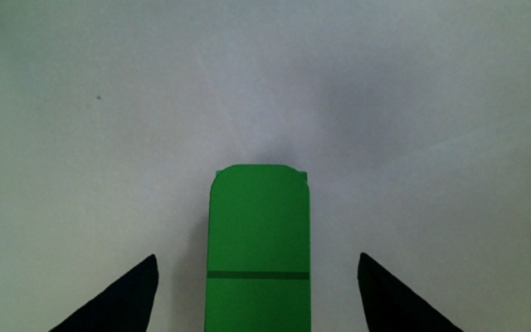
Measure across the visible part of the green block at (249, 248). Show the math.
True size ≈ 2.8 cm
Endpoints: (207, 248), (310, 248)
Size in pixels = 310 − 207 = 103 px
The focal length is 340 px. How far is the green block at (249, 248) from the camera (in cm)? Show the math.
Distance from the camera = focal length × true size / size in pixels = 340 × 2.8 / 103 = 9.2 cm
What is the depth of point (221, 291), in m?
0.09
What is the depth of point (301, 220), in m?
0.09
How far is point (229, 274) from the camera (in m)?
0.09
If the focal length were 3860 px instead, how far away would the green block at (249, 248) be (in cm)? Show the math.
Distance from the camera = focal length × true size / size in pixels = 3860 × 2.8 / 103 = 104.9 cm
